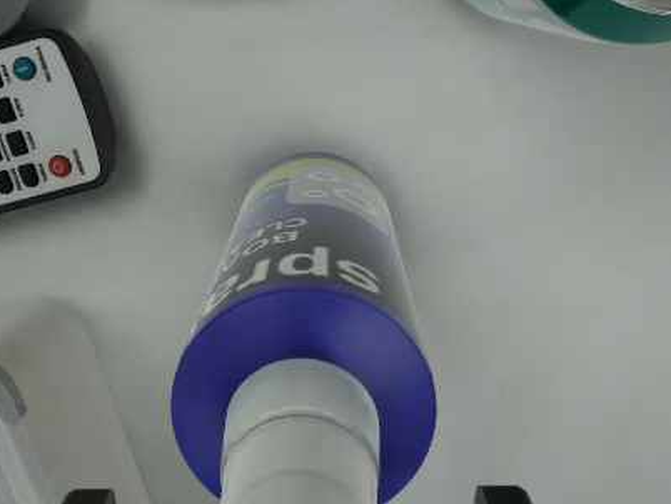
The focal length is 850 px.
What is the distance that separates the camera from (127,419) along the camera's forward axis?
313 millimetres

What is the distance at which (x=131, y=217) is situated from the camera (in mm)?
290

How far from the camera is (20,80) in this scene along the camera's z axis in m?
0.26

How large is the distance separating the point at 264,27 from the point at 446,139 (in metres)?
0.07

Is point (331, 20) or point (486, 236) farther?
point (486, 236)

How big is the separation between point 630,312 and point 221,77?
0.534ft

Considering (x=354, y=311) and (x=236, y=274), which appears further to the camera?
(x=236, y=274)

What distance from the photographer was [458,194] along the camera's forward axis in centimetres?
28.9

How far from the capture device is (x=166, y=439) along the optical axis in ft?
1.03

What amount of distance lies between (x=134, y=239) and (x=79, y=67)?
0.06 metres

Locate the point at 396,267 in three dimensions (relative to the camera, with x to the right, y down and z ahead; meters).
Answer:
(0.014, 0.004, 0.197)

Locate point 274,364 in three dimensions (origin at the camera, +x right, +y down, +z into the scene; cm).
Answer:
(-1.1, 2.0, 15.1)

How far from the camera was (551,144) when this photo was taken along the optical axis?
284mm

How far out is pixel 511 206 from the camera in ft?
0.95

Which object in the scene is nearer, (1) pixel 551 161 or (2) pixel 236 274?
(2) pixel 236 274

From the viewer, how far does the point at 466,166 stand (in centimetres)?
28.6

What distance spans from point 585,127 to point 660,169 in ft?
0.10
